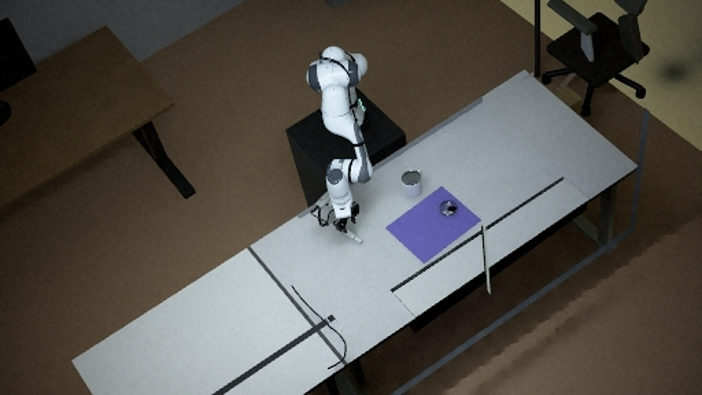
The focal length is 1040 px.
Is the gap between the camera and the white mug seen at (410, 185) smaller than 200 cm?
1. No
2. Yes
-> 1
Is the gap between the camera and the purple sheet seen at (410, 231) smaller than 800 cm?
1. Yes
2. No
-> 1
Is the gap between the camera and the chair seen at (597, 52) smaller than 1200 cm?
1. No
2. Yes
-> 2
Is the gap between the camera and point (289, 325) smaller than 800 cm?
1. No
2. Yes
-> 2
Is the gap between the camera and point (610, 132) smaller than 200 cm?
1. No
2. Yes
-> 1
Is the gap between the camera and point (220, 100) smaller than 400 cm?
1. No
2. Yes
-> 1
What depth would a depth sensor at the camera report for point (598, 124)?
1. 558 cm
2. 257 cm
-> 1
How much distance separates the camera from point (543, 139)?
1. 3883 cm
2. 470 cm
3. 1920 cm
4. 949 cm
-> 2
